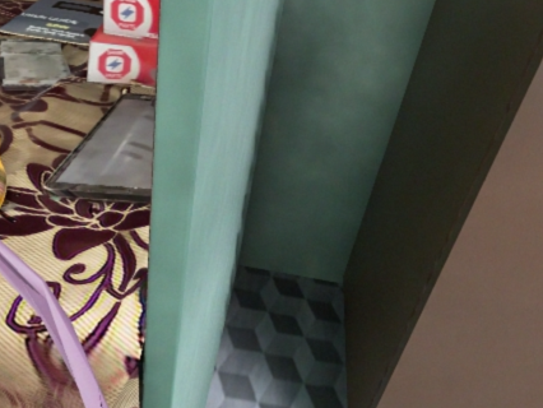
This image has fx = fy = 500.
<question>Judging from the image, how far is the red box located at (123, 55) from pixel (519, 273) (cm)? Return JSON.</question>
<answer>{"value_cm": 56.5}</answer>
<question>How far back from the lens is pixel (9, 223) (cm)? Return JSON.</question>
<answer>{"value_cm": 39.2}</answer>
<question>Answer this for the image: the red box located at (123, 55) closer to the camera than pixel (404, 68)? Return JSON.</question>
<answer>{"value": true}</answer>
